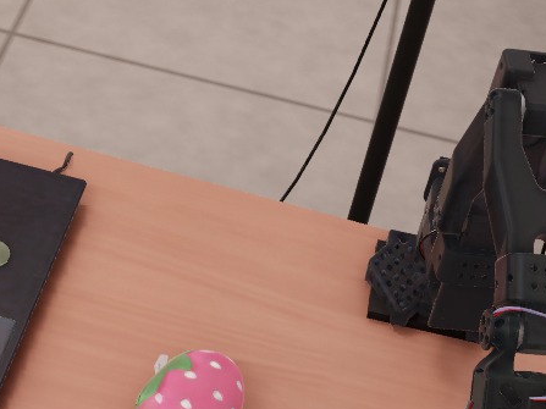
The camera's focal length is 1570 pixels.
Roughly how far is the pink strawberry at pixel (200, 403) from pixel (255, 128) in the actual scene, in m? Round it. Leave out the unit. 1.5
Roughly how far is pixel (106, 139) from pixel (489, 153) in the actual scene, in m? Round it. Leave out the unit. 1.5
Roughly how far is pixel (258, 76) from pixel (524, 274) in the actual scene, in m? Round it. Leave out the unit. 1.7
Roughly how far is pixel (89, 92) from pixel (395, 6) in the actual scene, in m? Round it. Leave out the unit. 0.6
